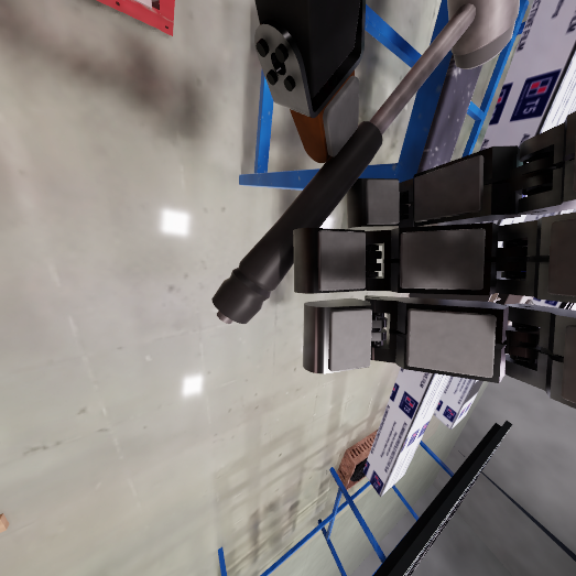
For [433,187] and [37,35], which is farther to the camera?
[37,35]

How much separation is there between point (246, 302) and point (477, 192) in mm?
125

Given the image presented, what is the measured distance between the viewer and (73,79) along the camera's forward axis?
616mm

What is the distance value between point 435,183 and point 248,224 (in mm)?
938

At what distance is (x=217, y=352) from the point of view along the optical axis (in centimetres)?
119.3

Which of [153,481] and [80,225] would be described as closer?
[80,225]

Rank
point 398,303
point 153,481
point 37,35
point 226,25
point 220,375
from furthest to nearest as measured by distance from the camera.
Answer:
1. point 153,481
2. point 220,375
3. point 226,25
4. point 37,35
5. point 398,303

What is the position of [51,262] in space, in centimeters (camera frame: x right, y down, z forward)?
(-74.8, -8.7, 76.6)

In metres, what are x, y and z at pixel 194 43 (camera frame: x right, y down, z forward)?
(-0.286, -0.785, 0.669)

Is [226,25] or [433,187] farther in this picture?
[226,25]

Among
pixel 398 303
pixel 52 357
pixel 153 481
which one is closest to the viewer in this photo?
pixel 398 303

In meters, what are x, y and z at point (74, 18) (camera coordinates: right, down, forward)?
(-0.542, -0.703, 0.571)

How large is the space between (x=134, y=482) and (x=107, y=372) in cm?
76.7

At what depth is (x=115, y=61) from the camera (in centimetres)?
62.7

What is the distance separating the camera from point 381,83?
3.161ft

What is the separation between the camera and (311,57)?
6.3cm

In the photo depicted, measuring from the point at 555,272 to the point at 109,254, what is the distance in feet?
3.425

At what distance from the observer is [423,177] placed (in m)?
0.110

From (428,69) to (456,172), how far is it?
0.060 m

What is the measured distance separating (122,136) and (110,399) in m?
1.054

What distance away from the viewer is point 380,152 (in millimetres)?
1123

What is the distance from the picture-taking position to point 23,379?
87.5 cm

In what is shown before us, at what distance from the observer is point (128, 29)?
0.610 meters
